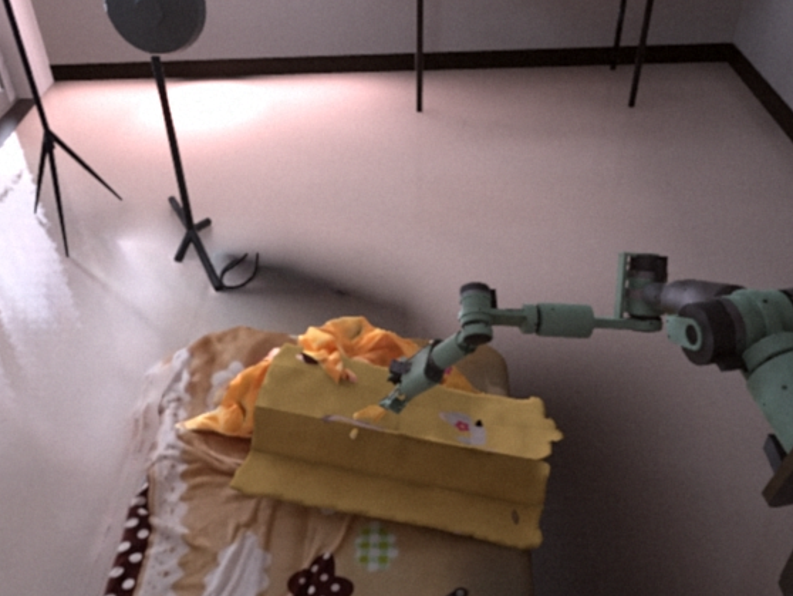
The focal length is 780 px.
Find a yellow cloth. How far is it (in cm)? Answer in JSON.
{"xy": [310, 426], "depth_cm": 183.5}
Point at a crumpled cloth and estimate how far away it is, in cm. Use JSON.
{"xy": [321, 354], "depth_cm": 195.6}
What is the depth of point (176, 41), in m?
2.859
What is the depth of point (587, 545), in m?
2.041
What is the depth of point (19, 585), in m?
2.063
